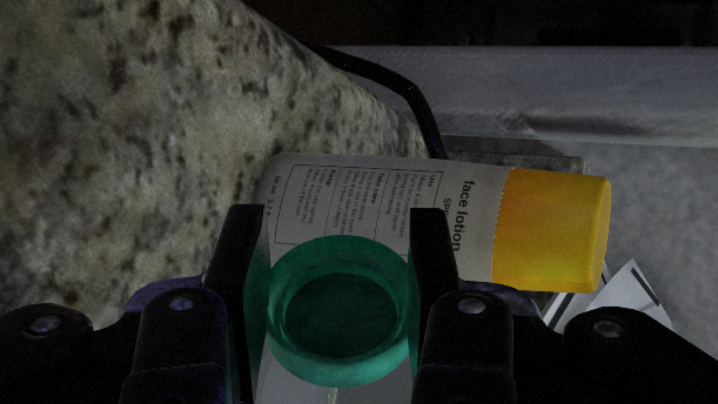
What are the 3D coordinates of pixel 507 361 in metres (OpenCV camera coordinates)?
(0.019, 0.021, 0.113)

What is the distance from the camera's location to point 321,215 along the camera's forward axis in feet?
0.931

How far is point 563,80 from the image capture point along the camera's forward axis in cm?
44.1

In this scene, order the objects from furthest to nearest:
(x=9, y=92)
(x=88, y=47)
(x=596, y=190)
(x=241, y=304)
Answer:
(x=596, y=190) → (x=88, y=47) → (x=9, y=92) → (x=241, y=304)

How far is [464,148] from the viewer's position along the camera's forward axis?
0.471 m

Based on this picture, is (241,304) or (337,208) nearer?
(241,304)

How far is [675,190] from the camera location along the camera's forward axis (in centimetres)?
42.3

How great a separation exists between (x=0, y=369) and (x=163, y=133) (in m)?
0.149

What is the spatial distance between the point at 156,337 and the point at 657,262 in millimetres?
348

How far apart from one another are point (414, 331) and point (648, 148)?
32.0cm

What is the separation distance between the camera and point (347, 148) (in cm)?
36.2

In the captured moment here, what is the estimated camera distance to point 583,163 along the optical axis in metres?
0.424

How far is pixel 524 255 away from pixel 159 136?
11.1 cm

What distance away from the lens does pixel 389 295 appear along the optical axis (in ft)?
0.582

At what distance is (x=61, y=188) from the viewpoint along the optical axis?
0.219 metres

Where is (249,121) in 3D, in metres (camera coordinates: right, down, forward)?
(-0.037, -0.027, 0.294)

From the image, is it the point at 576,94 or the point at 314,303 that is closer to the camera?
the point at 314,303
